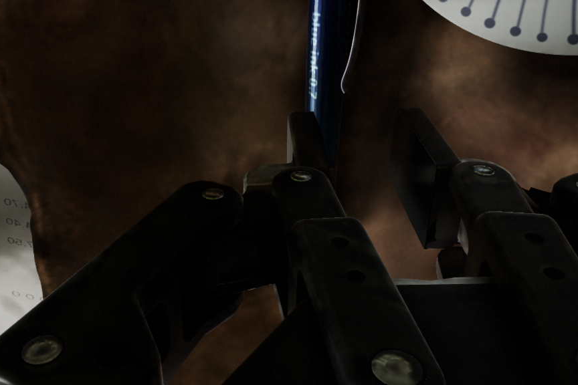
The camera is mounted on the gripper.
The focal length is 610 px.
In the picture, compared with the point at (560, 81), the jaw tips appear lower.
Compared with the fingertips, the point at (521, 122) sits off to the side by 5.2 cm right.
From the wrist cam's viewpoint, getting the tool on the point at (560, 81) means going up.
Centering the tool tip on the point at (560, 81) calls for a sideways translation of 5.8 cm right.
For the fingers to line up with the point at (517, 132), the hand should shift 5.1 cm right.
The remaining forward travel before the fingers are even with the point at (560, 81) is 0.9 cm.
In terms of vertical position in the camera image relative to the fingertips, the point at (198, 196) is further down.
